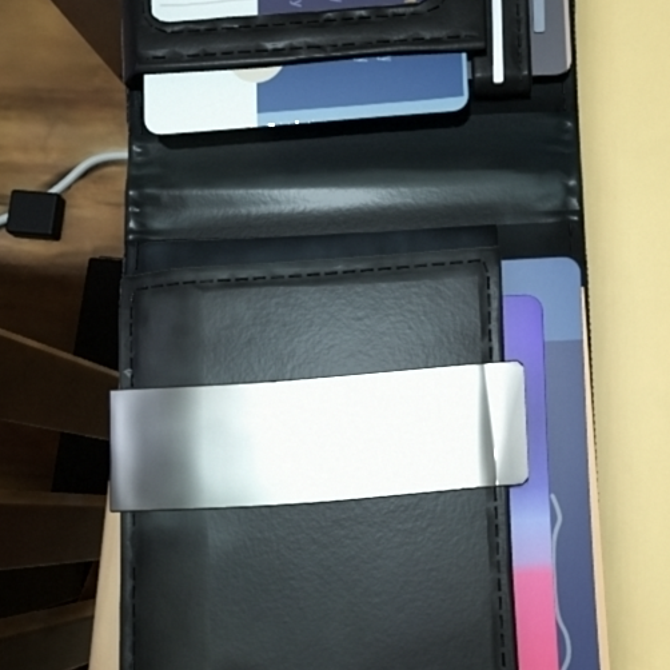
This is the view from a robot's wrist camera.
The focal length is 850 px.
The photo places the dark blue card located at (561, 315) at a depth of 141 millimetres.
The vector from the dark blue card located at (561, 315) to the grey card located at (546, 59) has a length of 47 millimetres.
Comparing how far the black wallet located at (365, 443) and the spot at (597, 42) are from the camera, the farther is the spot at (597, 42).
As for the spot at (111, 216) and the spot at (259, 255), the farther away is the spot at (111, 216).
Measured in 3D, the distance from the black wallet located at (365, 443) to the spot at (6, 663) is 200 millimetres.
